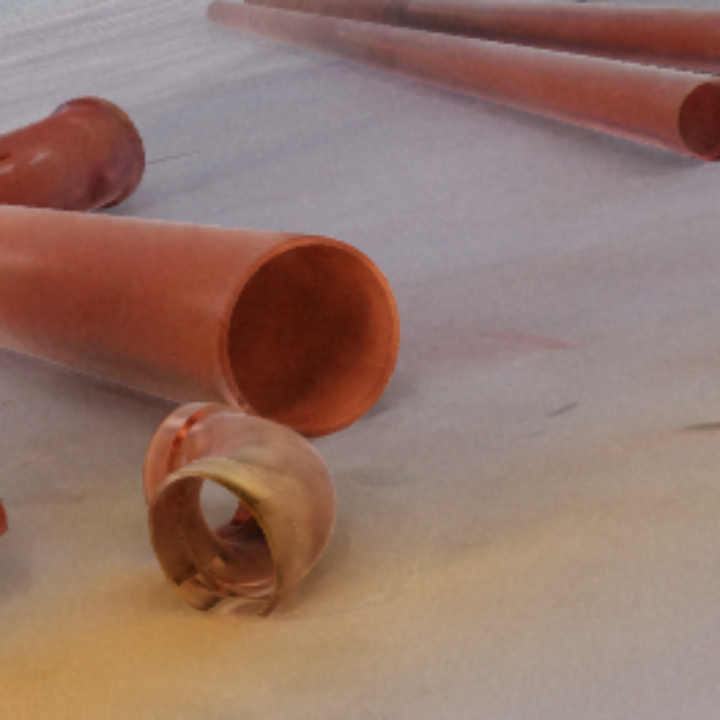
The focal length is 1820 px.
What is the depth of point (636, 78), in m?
1.495
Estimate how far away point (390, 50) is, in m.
2.418
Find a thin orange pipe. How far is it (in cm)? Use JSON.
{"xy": [641, 113], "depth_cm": 145.2}
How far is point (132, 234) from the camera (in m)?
1.107
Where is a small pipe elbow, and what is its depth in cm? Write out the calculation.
Location: (288, 469)
Opposite edges: (145, 499), (336, 522)
Size in the image = √((336 − 145)² + (522 − 499)²) = 192 px
Physical size ≈ 8.1 cm
Depth = focal length × physical size ÷ size in the image = 1820 × 8.1 ÷ 192 = 76.8 cm
